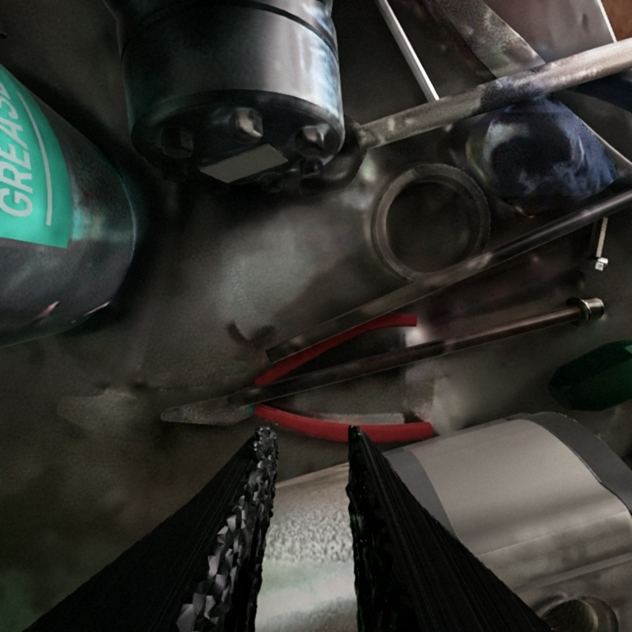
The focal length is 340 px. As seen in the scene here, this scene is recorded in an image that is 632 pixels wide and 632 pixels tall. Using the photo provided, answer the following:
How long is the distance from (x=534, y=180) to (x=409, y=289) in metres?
0.08

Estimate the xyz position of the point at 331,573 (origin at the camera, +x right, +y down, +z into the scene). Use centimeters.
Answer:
(0.5, 9.0, 11.9)

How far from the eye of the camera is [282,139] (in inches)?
5.12

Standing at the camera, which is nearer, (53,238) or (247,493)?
(247,493)

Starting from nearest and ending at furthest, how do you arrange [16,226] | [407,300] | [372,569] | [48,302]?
[372,569]
[16,226]
[48,302]
[407,300]

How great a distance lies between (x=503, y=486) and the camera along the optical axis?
0.428 ft

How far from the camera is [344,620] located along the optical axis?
0.11 m

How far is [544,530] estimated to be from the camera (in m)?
0.12

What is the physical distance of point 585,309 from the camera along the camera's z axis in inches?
7.09

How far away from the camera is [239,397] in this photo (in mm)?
175

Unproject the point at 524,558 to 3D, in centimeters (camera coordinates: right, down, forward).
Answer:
(7.0, 8.1, 11.3)

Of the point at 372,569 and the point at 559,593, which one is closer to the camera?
the point at 372,569

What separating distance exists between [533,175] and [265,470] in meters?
0.18

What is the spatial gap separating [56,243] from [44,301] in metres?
0.02

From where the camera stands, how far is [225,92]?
3.92 inches

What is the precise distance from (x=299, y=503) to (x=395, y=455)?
2.02 inches

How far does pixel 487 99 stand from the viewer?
0.16 m
